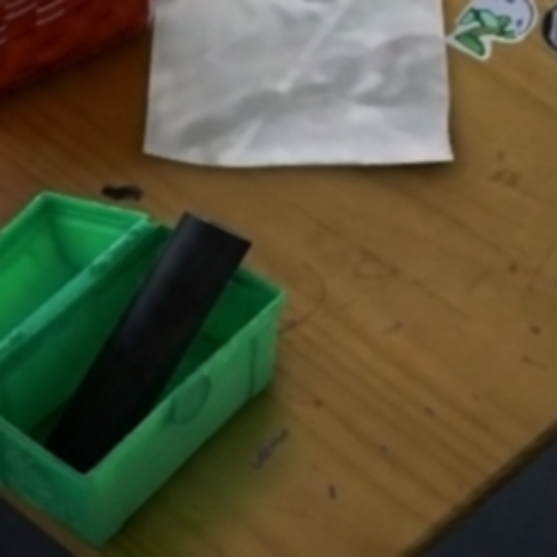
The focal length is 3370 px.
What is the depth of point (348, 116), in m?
1.736
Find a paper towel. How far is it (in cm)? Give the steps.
Location: (306, 47)
Endpoints: (152, 41), (447, 66)
Size in the image = sqrt((447 - 152)^2 + (66 - 41)^2) = 296 px
True size ≈ 15.6 cm
Depth = focal length * true size / size in the image = 3370 * 15.6 / 296 = 177.6 cm
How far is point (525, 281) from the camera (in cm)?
166.4
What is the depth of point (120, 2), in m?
1.750
